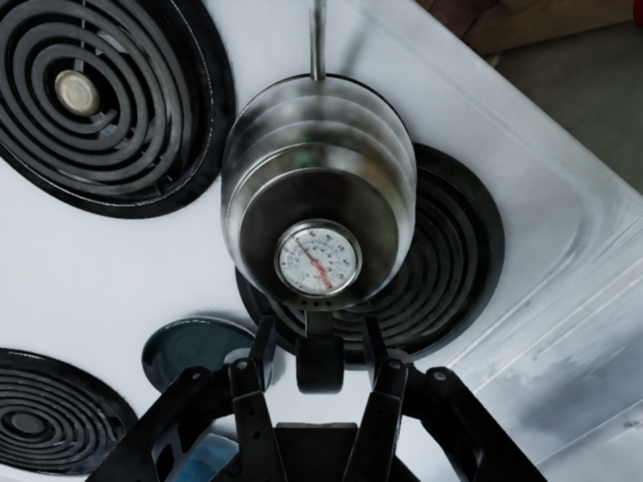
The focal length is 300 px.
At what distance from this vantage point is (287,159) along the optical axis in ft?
0.391

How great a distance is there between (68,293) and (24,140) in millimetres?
147

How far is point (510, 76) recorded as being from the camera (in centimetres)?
81.4

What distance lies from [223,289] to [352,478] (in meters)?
0.225

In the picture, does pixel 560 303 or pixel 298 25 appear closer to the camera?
pixel 298 25

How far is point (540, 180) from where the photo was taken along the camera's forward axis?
23.9cm

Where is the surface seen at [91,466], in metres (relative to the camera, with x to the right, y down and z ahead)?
(-0.320, 0.314, 0.412)

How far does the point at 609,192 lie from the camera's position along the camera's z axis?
0.238 meters

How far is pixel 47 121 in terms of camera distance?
20.3 cm

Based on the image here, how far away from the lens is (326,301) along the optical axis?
14.3cm

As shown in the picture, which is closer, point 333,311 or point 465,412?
point 465,412

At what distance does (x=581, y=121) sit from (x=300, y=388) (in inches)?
26.54

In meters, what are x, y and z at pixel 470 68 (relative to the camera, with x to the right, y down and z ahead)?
(0.100, -0.116, 0.199)

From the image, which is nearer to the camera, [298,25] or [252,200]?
[252,200]

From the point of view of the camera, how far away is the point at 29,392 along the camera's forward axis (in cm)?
33.3

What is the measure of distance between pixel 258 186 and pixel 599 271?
31.8 cm

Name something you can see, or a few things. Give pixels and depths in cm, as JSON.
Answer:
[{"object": "silver gooseneck kettle", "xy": [366, 125], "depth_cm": 14.3}]

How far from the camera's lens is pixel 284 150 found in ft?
0.401
